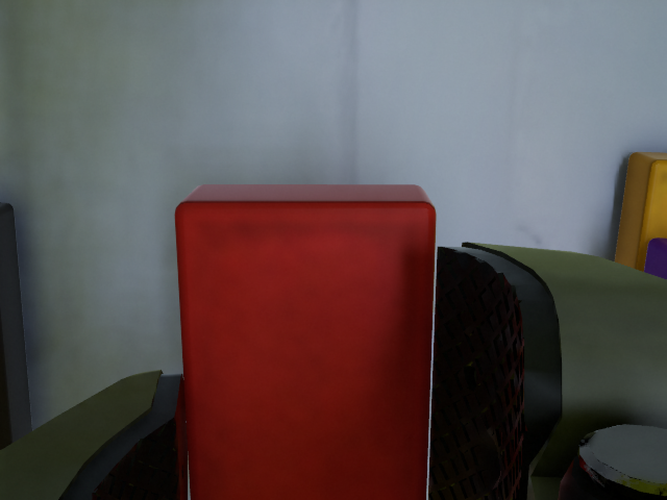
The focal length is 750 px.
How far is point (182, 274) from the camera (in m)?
0.09
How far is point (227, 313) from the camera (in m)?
0.09
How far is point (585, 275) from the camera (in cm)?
6.1
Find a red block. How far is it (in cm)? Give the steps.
Position in the image: (318, 349)
Edge pixels: (181, 342), (431, 342)
Apparent span = 431 - 181 = 250 px
Real span ~ 2.9 cm
Depth = focal length * real span / apparent span = 750 * 2.9 / 250 = 8.7 cm
